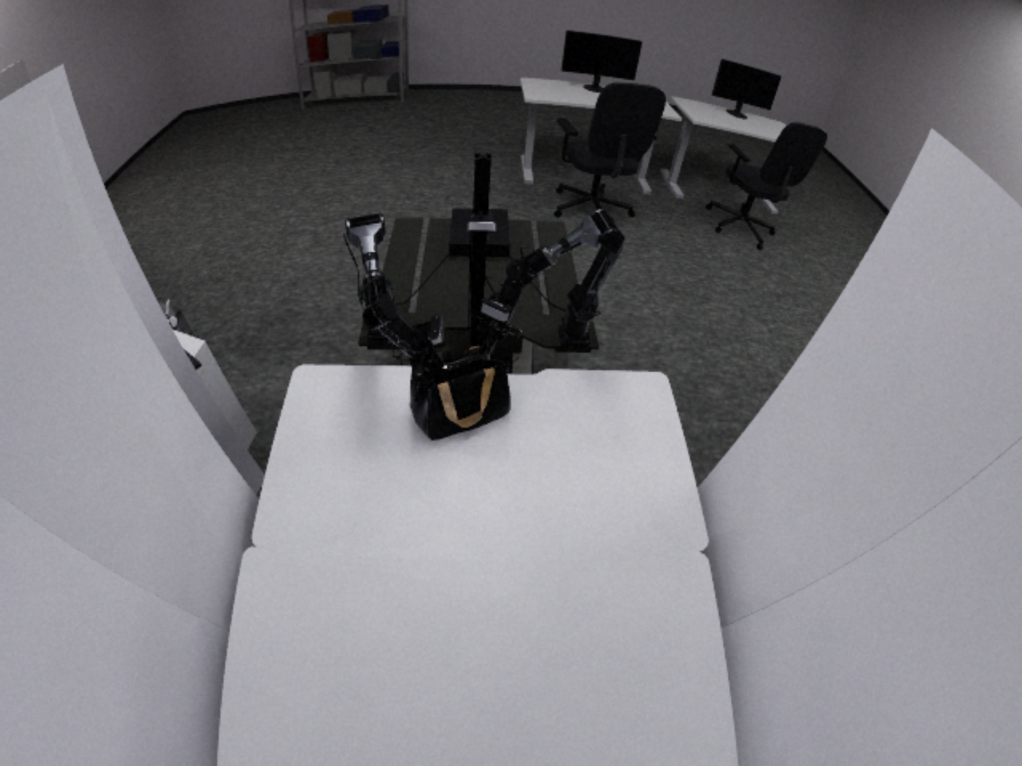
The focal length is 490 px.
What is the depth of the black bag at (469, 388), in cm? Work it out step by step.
Physical size ≈ 28.9 cm
Opposite edges: (413, 415), (507, 371)
Size in pixels = √((507 - 413)² + (415 - 371)²) = 104 px
Distance = focal length × physical size / size in pixels = 490 × 28.9 / 104 = 136.2 cm
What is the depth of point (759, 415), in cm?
102.6
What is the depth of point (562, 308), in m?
1.603
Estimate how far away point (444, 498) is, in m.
1.195
